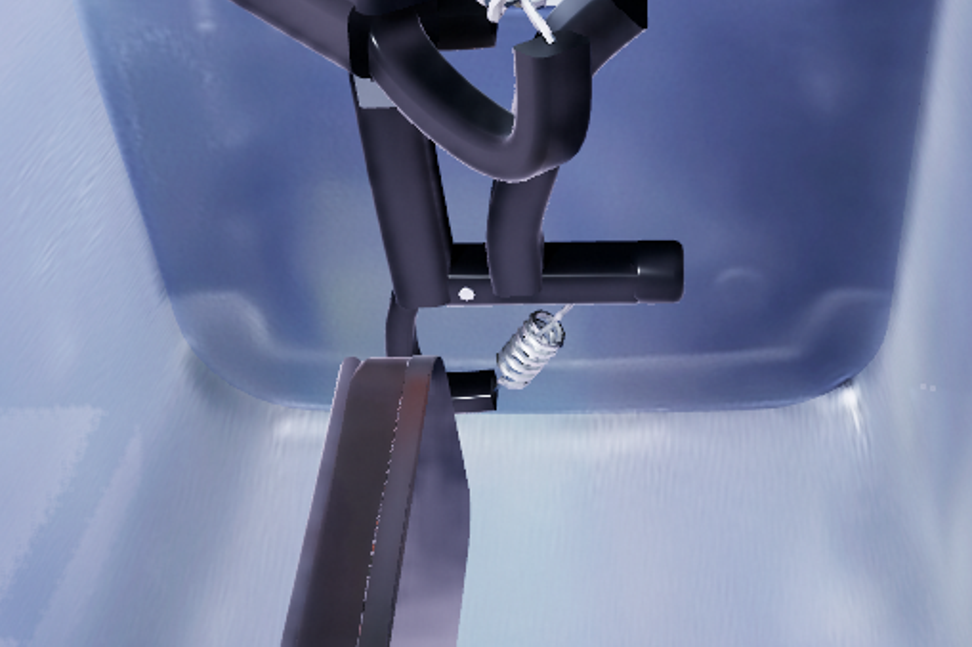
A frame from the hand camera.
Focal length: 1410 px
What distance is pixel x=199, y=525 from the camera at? Approximately 15.5 inches.
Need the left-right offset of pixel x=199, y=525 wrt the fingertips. Left 5.8 inches.
